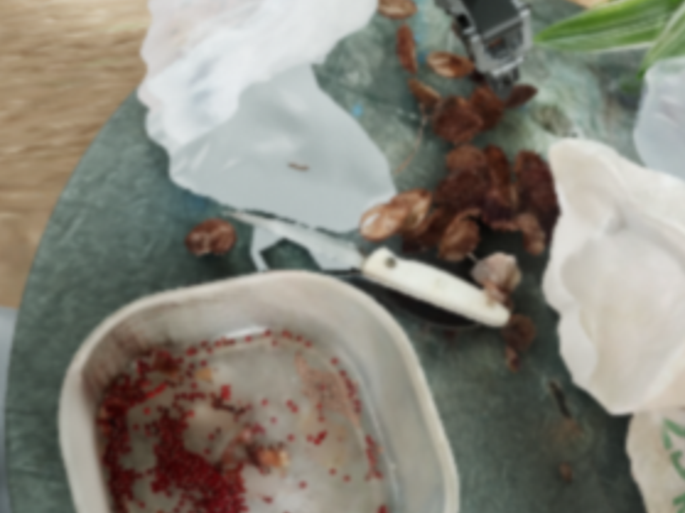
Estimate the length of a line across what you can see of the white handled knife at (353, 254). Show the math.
True size ≈ 21.1 cm
Edge pixels: (254, 216), (510, 315)
Size in pixels = √((510 − 254)² + (315 − 216)²) = 274 px
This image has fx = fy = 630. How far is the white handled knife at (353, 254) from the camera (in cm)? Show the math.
Depth = focal length × true size / size in pixels = 630 × 21.1 / 274 = 48.5 cm
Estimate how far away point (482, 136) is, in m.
0.574
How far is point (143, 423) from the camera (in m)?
0.373
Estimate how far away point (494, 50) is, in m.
0.372
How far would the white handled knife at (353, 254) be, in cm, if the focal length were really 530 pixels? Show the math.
Depth = focal length × true size / size in pixels = 530 × 21.1 / 274 = 40.8 cm
